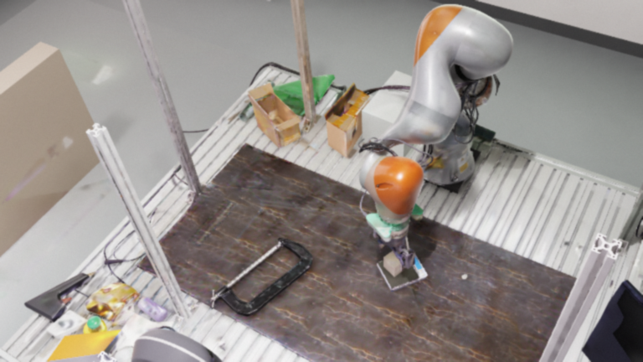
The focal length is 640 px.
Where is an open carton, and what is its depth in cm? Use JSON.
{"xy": [276, 114], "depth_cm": 241.4}
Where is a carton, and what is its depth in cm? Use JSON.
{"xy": [345, 126], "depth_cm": 219.0}
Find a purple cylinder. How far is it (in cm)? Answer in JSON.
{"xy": [146, 302], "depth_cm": 189.9}
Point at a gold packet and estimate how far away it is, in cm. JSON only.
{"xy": [118, 299], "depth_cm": 190.9}
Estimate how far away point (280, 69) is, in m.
2.627
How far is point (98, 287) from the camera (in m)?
1.999
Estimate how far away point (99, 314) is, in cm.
190.6
